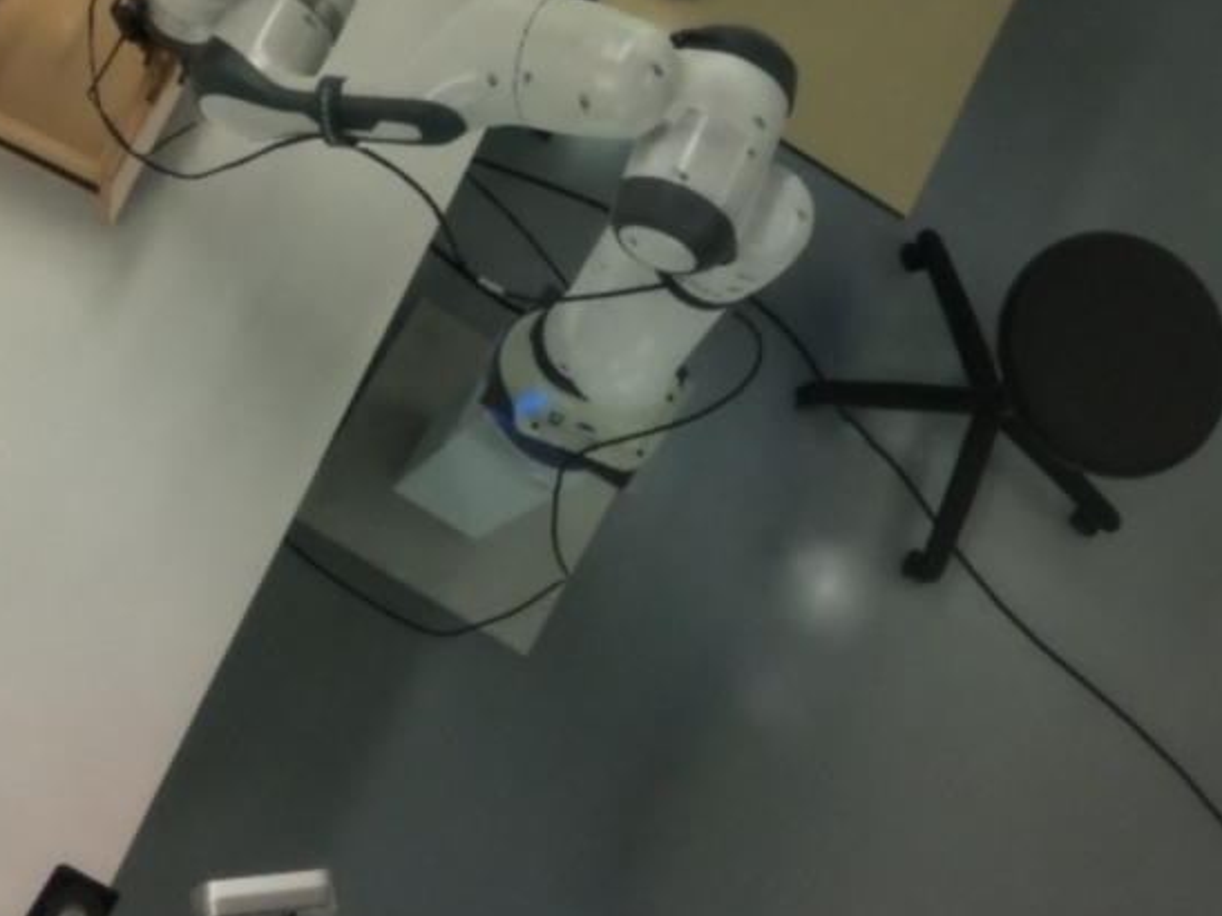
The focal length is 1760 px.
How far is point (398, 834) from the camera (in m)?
2.618
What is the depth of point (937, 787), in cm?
282.9
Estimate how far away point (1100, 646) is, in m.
2.937
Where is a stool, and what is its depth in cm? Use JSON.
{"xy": [1071, 360], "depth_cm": 245.3}
